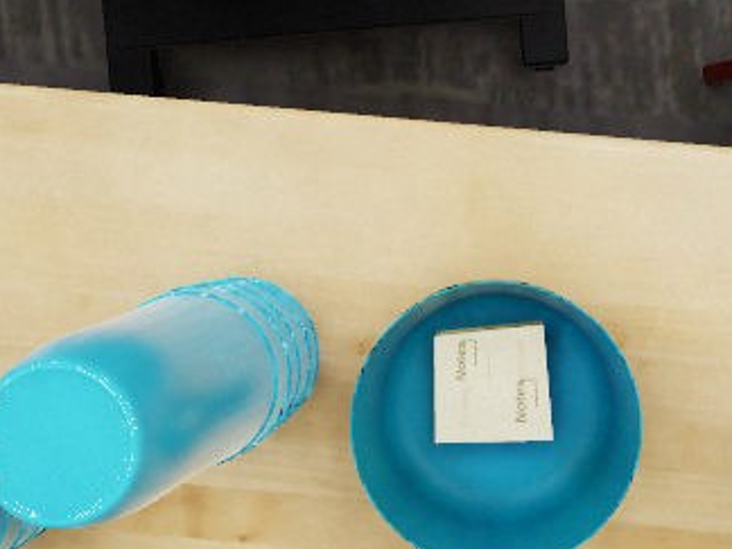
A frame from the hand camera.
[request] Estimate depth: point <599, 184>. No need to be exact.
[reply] Looks like 16 in.
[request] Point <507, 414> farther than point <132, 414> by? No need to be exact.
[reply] Approximately 5 in.
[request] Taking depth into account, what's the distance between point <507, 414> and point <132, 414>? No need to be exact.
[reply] Straight line: 7 in.
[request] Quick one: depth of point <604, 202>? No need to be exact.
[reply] Its depth is about 16 in.
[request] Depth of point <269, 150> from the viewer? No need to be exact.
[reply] Looks like 17 in.
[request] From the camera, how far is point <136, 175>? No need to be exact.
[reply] Roughly 17 in.
